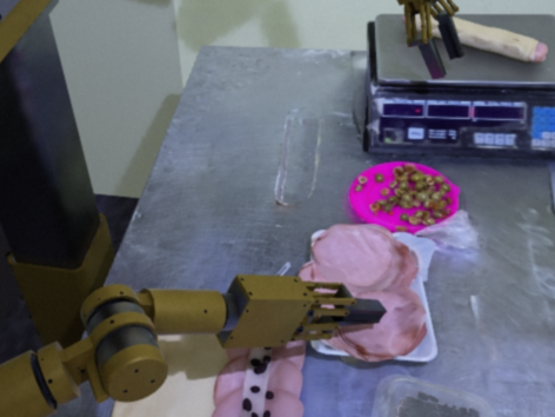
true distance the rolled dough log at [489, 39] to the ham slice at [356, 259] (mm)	524
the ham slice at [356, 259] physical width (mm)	112
